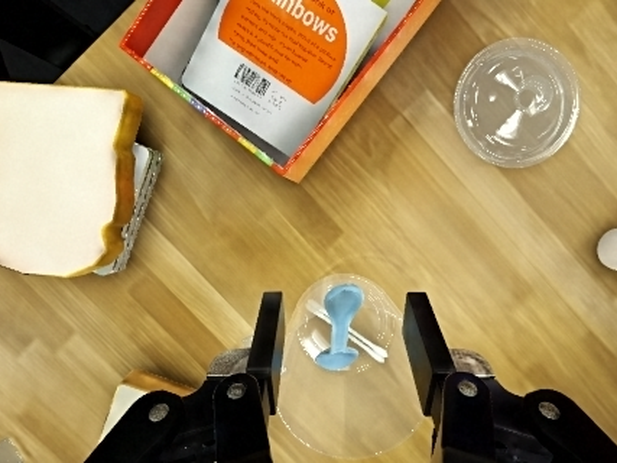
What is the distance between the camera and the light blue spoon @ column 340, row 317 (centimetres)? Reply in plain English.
Somewhere near 19.2 cm.

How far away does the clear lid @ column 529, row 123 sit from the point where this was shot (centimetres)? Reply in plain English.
About 24.7 cm.

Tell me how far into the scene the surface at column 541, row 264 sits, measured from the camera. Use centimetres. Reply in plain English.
Roughly 27.5 cm from the viewpoint.

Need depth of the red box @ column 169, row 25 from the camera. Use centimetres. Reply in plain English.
Roughly 20.2 cm from the viewpoint.

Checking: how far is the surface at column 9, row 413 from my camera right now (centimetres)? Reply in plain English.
Its depth is about 31.1 cm.

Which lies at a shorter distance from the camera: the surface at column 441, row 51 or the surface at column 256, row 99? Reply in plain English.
Going with the surface at column 256, row 99.

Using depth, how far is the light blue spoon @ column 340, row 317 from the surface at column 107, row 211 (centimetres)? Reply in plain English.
Roughly 17.4 cm in a straight line.

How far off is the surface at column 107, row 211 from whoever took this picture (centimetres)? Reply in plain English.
24.9 cm from the camera.

